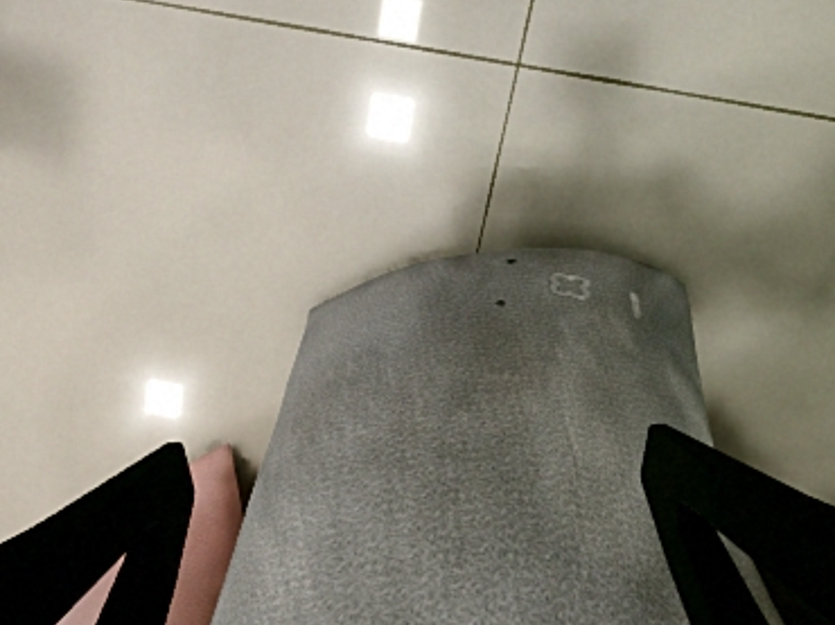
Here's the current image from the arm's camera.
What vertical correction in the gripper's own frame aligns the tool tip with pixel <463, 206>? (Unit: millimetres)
52 down

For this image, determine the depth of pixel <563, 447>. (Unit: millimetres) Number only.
235

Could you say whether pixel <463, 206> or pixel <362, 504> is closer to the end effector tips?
pixel <362, 504>

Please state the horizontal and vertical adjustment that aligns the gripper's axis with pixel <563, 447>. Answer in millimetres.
65 to the right / 82 down

